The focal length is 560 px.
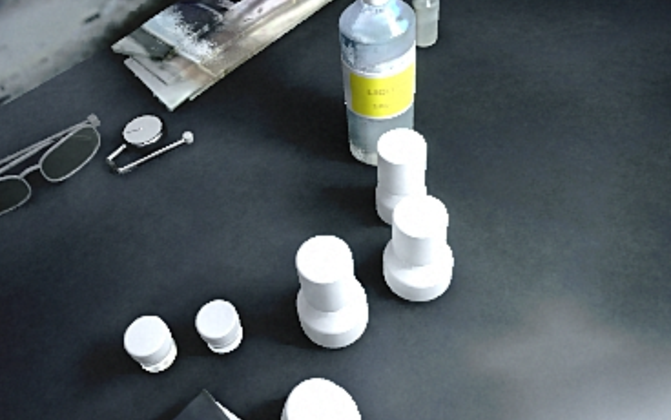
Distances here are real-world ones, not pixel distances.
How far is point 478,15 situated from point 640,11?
0.13 m

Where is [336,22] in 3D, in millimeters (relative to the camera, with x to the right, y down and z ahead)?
(-2, -179, 526)

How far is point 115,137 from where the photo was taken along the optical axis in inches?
17.88

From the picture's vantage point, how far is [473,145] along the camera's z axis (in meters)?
0.42

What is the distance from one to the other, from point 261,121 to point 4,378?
256mm

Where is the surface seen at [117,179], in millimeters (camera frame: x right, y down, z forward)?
(-173, -24, 424)

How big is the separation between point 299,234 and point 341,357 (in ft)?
0.29

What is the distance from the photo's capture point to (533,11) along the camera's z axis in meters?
0.51

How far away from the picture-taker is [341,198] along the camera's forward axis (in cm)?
39.6

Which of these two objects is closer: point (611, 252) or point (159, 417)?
point (159, 417)

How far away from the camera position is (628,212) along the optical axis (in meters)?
0.37

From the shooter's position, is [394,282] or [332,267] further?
[394,282]

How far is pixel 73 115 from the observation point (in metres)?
0.48

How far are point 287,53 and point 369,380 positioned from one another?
1.008ft

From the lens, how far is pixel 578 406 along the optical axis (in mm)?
304

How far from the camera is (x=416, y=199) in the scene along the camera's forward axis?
0.31 metres
